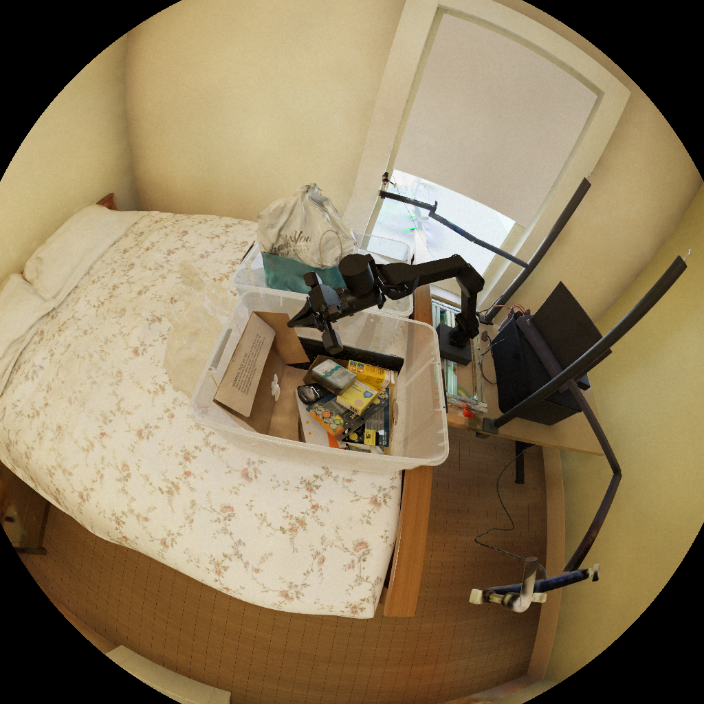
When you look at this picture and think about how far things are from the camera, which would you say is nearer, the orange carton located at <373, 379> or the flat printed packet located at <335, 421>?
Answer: the flat printed packet
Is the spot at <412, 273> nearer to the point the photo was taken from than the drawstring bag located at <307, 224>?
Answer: yes
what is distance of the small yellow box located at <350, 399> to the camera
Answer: 71.6 centimeters
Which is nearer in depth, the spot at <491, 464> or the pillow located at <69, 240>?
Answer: the pillow located at <69, 240>
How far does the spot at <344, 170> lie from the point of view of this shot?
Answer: 122.6 centimeters
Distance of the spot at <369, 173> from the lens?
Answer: 120.6 centimeters
